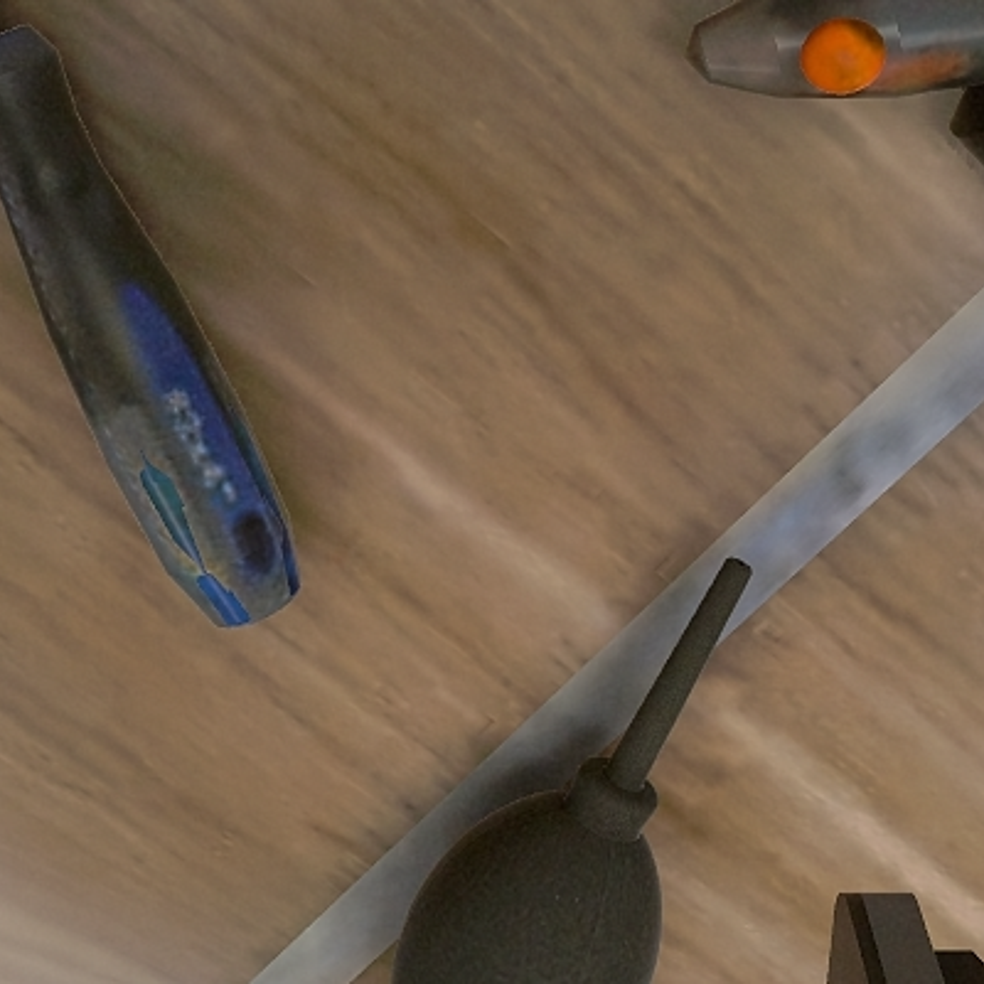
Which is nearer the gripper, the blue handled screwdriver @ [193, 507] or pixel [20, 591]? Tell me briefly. It's the blue handled screwdriver @ [193, 507].
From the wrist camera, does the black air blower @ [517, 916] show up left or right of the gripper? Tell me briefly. Right!
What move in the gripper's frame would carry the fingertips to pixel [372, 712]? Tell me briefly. It's 21 mm left, 86 mm down and 169 mm forward.
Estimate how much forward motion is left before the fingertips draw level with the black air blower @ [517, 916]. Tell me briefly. That'd be 124 mm.
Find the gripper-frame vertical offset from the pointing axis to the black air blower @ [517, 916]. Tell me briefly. Move 105 mm down.
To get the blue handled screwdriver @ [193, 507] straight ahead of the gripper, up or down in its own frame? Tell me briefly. Shift down.
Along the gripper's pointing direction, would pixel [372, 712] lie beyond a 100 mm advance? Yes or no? Yes
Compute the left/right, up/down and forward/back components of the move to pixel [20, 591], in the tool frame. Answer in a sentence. The gripper should go 95 mm left, 56 mm down and 169 mm forward.
